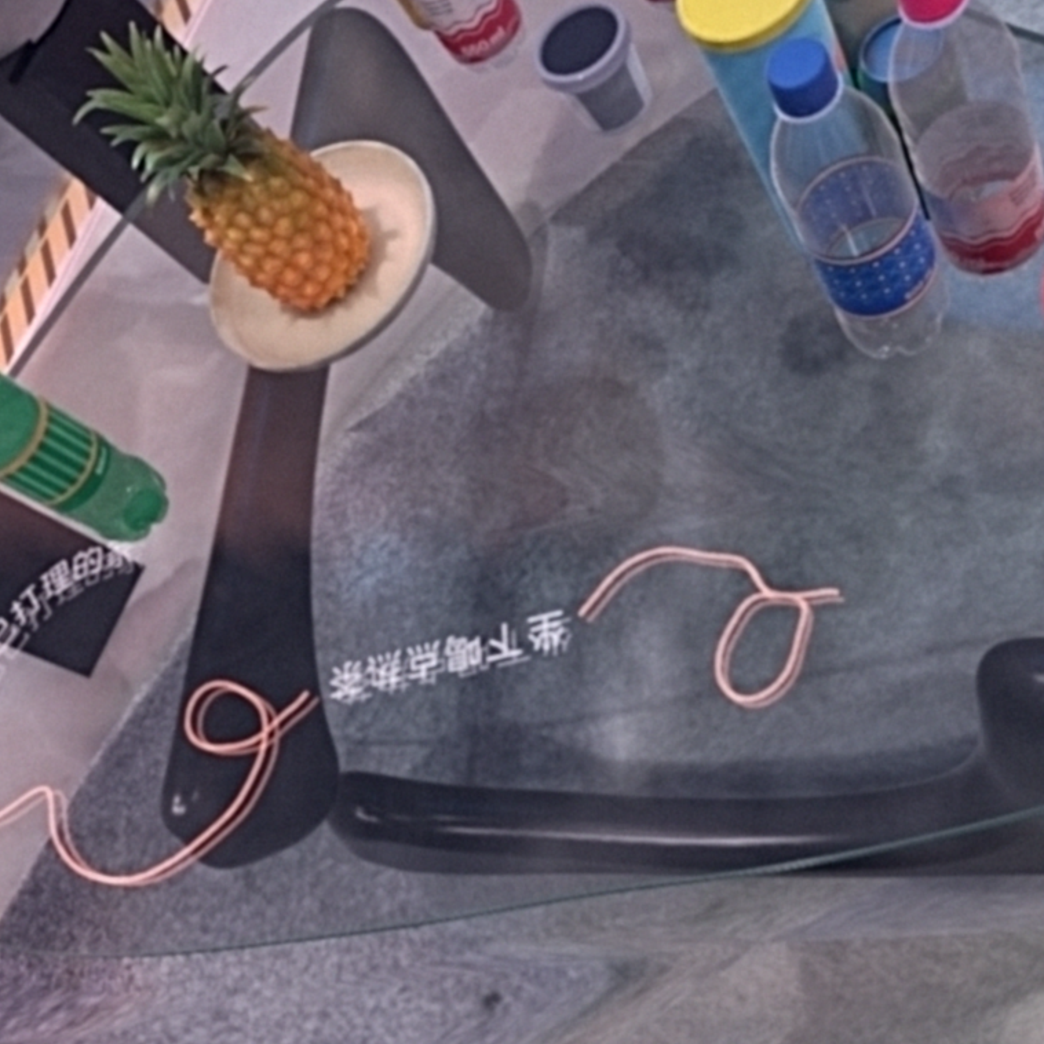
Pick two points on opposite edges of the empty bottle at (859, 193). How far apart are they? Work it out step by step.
Actual size ≈ 6.2 cm
Endpoints: (793, 222), (908, 173)
Size in pixels = sqrt((908 - 793)^2 + (222 - 173)^2) = 125 px
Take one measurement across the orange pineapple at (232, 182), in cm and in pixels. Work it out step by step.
Actual size ≈ 20.8 cm
Endpoints: (119, 47), (329, 298)
Size in pixels = sqrt((329 - 119)^2 + (298 - 47)^2) = 327 px
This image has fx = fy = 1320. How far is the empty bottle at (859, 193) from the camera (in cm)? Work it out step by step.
Distance = focal length * actual size / size in pixels = 1320 * 6.2 / 125 = 65.5 cm
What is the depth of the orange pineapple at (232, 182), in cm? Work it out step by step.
Distance = focal length * actual size / size in pixels = 1320 * 20.8 / 327 = 84.0 cm
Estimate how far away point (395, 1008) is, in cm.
117.7
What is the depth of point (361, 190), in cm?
100.6
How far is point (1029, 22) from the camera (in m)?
1.314
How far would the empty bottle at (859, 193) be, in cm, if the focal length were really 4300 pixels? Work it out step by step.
Distance = focal length * actual size / size in pixels = 4300 * 6.2 / 125 = 213.3 cm
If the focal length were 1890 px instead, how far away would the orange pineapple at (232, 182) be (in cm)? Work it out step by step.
Distance = focal length * actual size / size in pixels = 1890 * 20.8 / 327 = 120.2 cm
